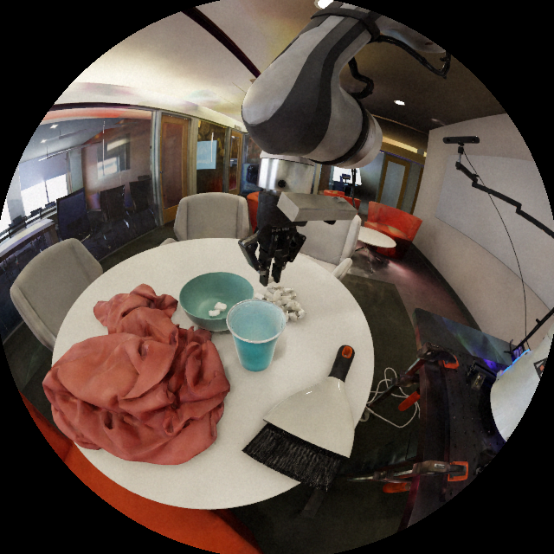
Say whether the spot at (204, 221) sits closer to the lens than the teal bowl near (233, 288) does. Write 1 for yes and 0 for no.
0

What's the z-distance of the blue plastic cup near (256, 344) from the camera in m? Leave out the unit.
0.267

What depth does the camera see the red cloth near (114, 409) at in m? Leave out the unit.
0.163

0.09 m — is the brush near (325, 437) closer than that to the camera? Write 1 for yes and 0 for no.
0

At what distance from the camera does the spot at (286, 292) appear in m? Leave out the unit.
0.537

